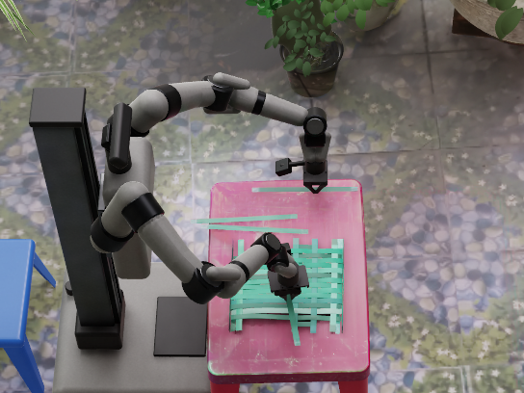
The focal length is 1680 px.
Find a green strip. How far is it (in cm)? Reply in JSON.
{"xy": [275, 229], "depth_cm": 465.4}
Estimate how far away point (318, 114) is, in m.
4.466
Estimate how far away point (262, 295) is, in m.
4.538
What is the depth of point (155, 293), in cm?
491.1
